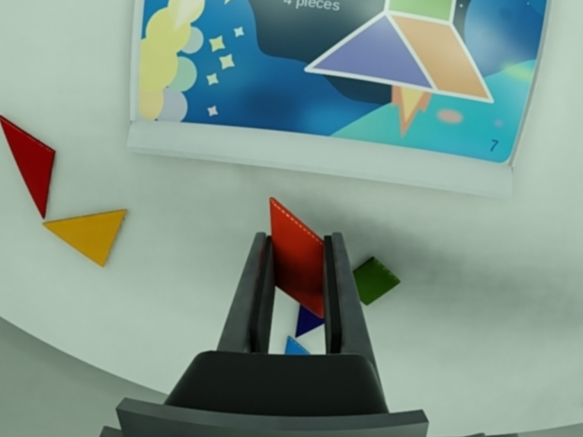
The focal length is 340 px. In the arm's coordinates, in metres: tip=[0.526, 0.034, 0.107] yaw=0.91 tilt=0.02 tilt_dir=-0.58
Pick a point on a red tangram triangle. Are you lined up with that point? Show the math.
Red tangram triangle: at (29, 155)
Where the gripper would land: (301, 200)
Offset right in the image ≈ -0.179 m
Offset up in the image ≈ 0.035 m
Image right, in the arm's axes = (cos(yaw), sin(yaw)) = (cos(0.91), sin(0.91)) = (0.614, 0.790)
Image up, in the arm's axes = (-sin(yaw), cos(yaw)) = (-0.790, 0.614)
Move = offset right * image right + offset up * image up = -0.179 * (0.614, 0.790) + 0.035 * (-0.790, 0.614) = (-0.138, -0.120) m
New position = tip + move = (0.526, 0.034) + (-0.138, -0.120) = (0.388, -0.086) m
Length of the move = sqrt((-0.138)^2 + (-0.120)^2) = 0.183 m
Lined up (within 0.02 m)? 0.183 >= 0.02, so no
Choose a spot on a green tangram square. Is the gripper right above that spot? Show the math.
Green tangram square: at (371, 282)
Where the gripper would land: (301, 200)
Offset right in the image ≈ 0.045 m
Offset up in the image ≈ -0.058 m
Image right, in the arm's axes = (cos(yaw), sin(yaw)) = (cos(0.91), sin(0.91)) = (0.614, 0.790)
Image up, in the arm's axes = (-sin(yaw), cos(yaw)) = (-0.790, 0.614)
Move = offset right * image right + offset up * image up = 0.045 * (0.614, 0.790) + (-0.058) * (-0.790, 0.614) = (0.073, 0.000) m
New position = tip + move = (0.526, 0.034) + (0.073, 0.000) = (0.599, 0.034) m
Length of the move = sqrt(0.073^2 + 0.000^2) = 0.073 m
Lined up (within 0.02 m)? 0.073 >= 0.02, so no
